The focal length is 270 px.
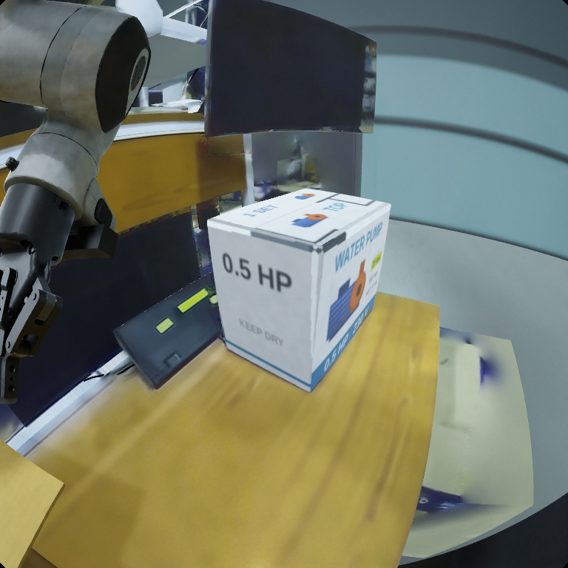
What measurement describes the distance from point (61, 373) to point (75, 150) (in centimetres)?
39.6

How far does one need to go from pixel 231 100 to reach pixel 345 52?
0.315 meters

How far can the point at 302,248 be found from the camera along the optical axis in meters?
0.300

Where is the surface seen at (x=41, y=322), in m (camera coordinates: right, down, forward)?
(-0.176, 0.028, 0.143)

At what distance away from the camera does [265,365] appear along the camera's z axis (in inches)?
18.04

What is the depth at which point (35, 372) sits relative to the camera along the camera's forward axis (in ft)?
1.002

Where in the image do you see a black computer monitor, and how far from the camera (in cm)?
(274,89), 41.9 cm

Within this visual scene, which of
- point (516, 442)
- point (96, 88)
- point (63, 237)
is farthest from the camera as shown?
point (516, 442)

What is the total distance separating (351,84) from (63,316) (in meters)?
0.752

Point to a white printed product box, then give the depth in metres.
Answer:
(308, 310), 0.336 metres

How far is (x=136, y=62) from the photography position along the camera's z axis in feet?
0.460

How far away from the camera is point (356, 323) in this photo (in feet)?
1.709

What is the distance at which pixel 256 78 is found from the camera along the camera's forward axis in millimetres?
390

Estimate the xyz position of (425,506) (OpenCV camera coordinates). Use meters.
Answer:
(0.264, 0.415, 0.344)

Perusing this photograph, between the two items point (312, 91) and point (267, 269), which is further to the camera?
point (312, 91)

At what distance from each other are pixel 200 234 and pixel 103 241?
582 millimetres

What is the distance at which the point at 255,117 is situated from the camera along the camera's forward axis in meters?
0.429

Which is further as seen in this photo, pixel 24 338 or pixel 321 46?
pixel 321 46

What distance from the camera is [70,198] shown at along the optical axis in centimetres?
17.2
